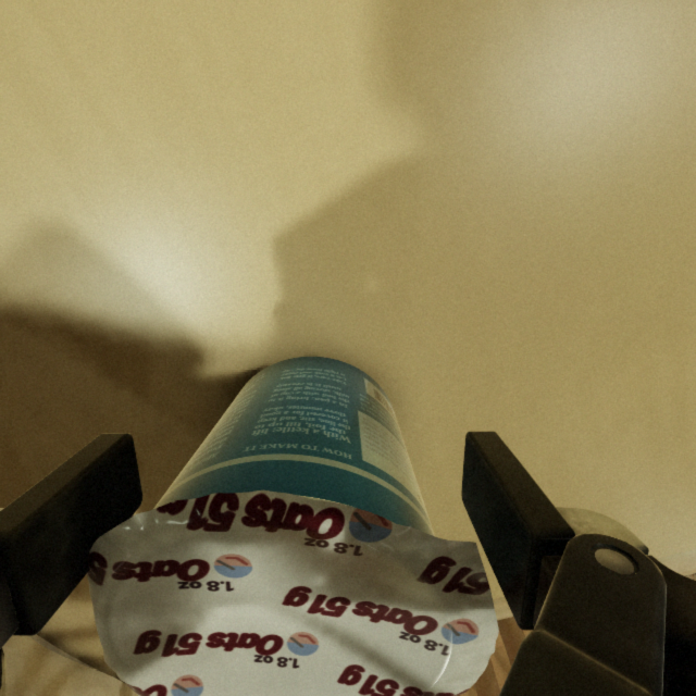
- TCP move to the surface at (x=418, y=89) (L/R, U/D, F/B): 33 mm to the right, 102 mm up, 28 mm forward
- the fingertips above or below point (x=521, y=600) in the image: above
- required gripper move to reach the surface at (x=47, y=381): 114 mm to the left, 2 mm up, 47 mm forward
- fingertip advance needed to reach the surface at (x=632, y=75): 27 mm
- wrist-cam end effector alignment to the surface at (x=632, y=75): 96 mm to the right, 105 mm up
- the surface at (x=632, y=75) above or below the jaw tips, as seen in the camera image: above
